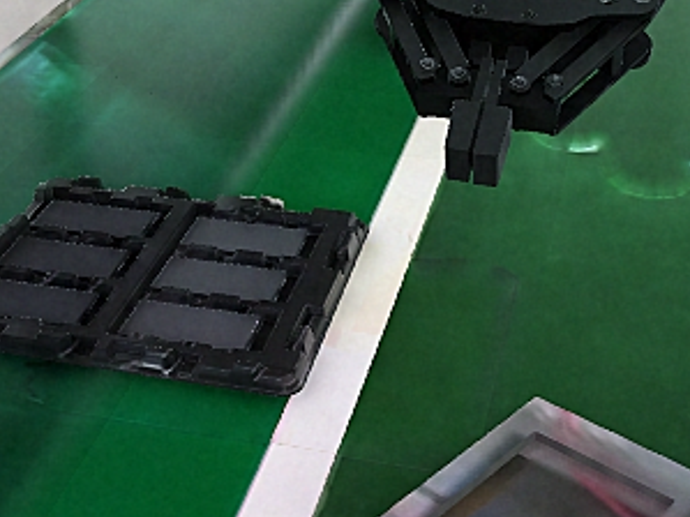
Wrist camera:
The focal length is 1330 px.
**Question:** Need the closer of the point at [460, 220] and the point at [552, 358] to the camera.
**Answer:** The point at [552, 358]

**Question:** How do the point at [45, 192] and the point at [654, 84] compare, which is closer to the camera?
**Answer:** The point at [45, 192]

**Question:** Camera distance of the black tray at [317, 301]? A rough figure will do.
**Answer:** 90 centimeters

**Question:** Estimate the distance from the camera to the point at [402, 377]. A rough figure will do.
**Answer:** 85 centimeters

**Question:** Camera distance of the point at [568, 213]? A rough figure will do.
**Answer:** 103 centimeters

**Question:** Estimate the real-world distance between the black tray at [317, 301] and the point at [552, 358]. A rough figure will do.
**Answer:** 16 centimeters

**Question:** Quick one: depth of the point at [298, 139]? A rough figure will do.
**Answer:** 114 centimeters

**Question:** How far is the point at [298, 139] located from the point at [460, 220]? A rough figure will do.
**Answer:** 19 centimeters

